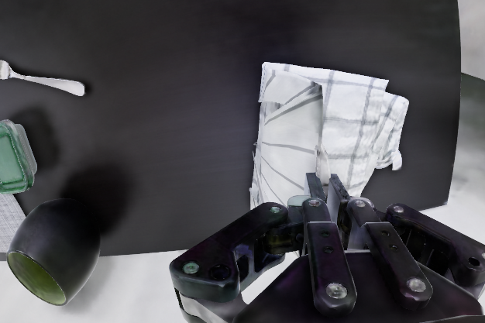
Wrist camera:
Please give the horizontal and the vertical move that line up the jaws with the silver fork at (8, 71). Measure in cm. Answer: Just 32.5 centimetres left and 10.6 centimetres up.
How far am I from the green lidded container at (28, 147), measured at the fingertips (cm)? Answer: Around 32.6 centimetres, I'd say.
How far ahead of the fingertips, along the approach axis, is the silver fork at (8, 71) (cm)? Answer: Roughly 7.6 centimetres ahead of the tips.
